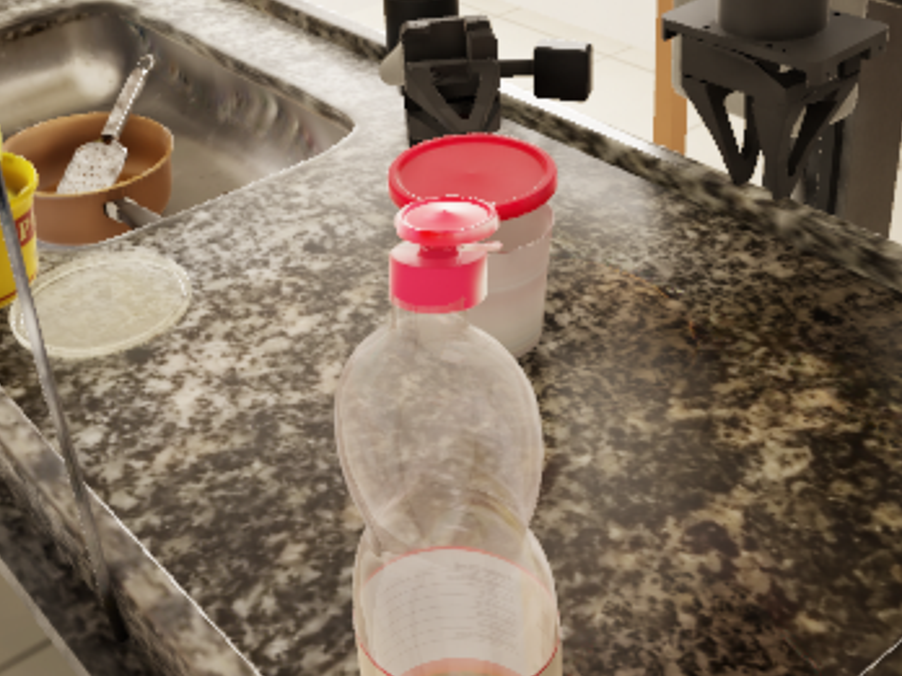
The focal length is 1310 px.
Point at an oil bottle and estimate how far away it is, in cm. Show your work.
Position in the image: (460, 516)
Opposite edges: (342, 468), (543, 448)
Apparent size = √((543 − 342)² + (468 − 448)²) = 202 px
True size ≈ 7.2 cm
Distance from the camera = focal length × true size / apparent size = 1310 × 7.2 / 202 = 46.7 cm
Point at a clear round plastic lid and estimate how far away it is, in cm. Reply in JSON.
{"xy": [97, 317], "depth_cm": 94.5}
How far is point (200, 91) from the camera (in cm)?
147.4
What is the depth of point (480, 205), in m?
0.457
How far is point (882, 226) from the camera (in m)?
1.418
